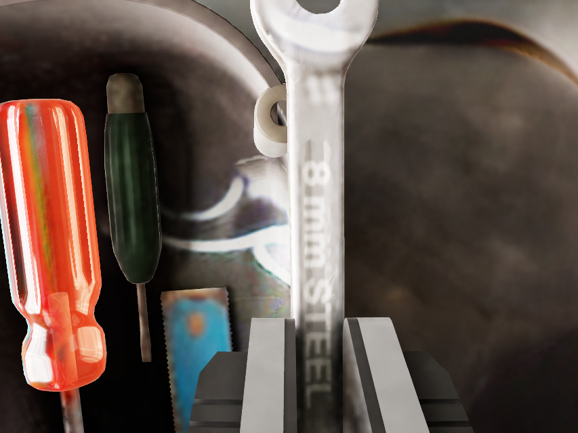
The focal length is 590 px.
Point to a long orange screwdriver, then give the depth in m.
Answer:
(48,199), 0.171 m

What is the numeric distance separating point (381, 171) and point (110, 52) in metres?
0.097

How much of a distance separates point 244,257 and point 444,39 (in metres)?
0.100

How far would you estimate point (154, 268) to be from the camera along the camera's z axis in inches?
7.66

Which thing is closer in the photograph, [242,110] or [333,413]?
[333,413]

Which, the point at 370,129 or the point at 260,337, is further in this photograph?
the point at 370,129

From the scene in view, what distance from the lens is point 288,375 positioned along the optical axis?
0.077m

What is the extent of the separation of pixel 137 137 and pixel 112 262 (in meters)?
0.048

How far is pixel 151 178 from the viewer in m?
0.187

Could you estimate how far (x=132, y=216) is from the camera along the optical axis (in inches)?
7.29

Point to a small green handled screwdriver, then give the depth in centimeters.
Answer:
[130, 227], 18.6 centimeters

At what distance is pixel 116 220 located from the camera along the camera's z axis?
0.186 m

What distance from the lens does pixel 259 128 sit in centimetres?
13.5

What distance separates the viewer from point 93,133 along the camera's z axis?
0.644 feet

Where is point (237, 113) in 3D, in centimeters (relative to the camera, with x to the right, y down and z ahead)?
(-1.7, -3.4, 19.4)

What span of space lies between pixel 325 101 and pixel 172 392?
0.489 ft

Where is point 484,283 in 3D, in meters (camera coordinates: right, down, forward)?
(0.070, 0.024, 0.211)

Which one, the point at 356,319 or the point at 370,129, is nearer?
the point at 356,319

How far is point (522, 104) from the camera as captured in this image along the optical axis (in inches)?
7.93
